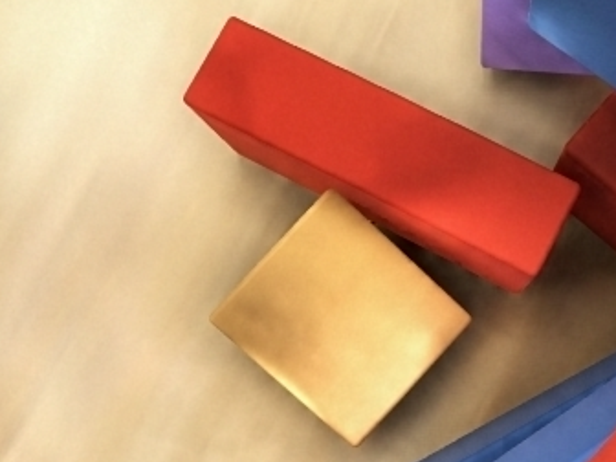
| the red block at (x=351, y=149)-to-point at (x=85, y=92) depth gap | 5.4 cm |
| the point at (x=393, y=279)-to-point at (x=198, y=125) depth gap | 3.3 cm |
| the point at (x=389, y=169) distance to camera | 12.8 cm |
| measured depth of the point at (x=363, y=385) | 14.5 cm |
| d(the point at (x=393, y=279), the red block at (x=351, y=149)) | 2.9 cm |
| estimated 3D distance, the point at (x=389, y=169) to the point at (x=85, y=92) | 8.9 cm |
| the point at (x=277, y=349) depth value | 14.5 cm |
